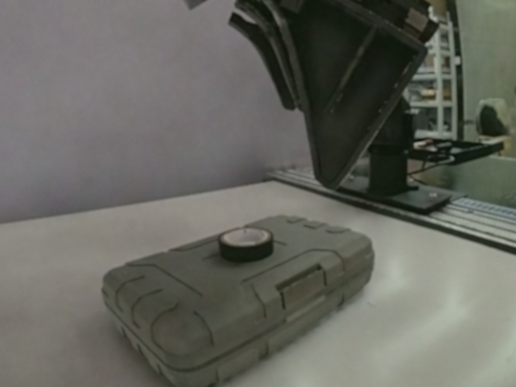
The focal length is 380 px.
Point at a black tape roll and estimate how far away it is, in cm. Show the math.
Position in the image: (234, 247)
Edge pixels: (218, 245), (273, 245)
Apparent size = 273 − 218 = 55 px
Actual size ≈ 4.1 cm
Depth = focal length × actual size ÷ apparent size = 380 × 4.1 ÷ 55 = 28.3 cm
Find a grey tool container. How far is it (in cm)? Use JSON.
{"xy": [207, 324], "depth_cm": 19.0}
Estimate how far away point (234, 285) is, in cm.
22.6
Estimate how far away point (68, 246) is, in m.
0.44
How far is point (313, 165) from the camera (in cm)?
17.5
